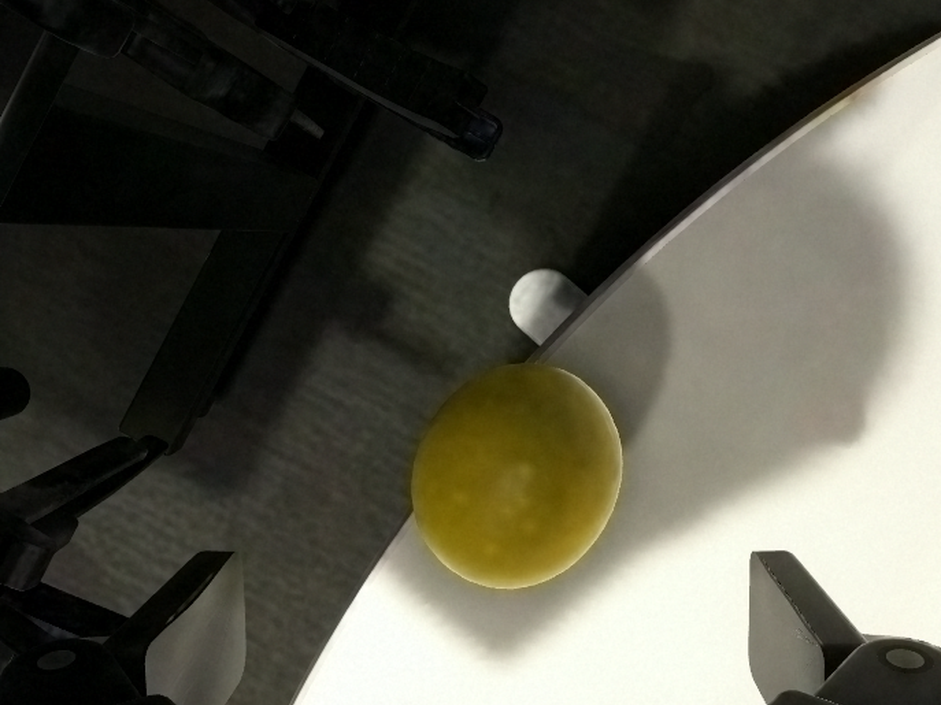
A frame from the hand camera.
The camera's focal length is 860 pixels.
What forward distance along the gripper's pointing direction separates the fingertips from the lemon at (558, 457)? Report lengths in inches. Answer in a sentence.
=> The lemon at (558, 457) lies ahead of the gripper tips, along the gripper axis, by 1.9in.
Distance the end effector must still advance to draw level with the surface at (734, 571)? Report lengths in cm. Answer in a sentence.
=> Counting only the direction the gripper points, the surface at (734, 571) is ahead of the jaw tips by 10.1cm.
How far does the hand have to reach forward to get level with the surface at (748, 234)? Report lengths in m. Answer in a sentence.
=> The axial distance from the jaws to the surface at (748, 234) is 0.101m.
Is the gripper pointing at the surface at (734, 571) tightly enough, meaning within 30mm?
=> No
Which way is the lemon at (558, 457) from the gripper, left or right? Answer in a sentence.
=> The lateral correction needed for the lemon at (558, 457) is to the right.
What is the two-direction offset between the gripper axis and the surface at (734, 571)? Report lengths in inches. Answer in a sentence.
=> In gripper coordinates, pointing the fingers straight at the surface at (734, 571) calls for a shift of 2.7in to the right and 1.6in down.
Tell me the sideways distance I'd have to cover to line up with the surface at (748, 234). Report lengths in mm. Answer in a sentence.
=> The lateral offset of the surface at (748, 234) from the gripper fingertips is 71mm to the right.
